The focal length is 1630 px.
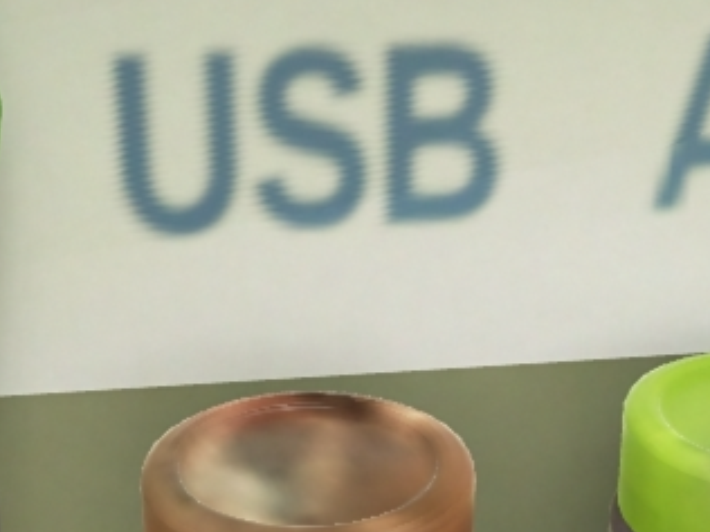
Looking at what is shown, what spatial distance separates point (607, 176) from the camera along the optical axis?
223mm

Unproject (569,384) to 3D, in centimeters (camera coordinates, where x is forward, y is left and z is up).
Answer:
(23.6, -3.1, -1.7)

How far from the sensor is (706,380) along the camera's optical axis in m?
0.222

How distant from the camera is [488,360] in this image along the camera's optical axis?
0.232m

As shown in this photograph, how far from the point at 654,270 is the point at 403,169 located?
1.57 inches

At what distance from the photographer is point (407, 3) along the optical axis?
211 millimetres

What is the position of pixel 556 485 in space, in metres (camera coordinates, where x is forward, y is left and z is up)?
(0.242, -0.030, -0.033)

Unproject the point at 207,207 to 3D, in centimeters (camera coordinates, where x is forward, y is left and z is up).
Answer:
(21.7, 2.0, 0.8)

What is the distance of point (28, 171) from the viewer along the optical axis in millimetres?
212

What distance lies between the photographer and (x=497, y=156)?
0.723ft

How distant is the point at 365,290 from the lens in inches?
8.86

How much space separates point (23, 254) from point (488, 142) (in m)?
0.064

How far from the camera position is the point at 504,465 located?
239mm

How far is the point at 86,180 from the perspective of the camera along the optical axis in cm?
21.4
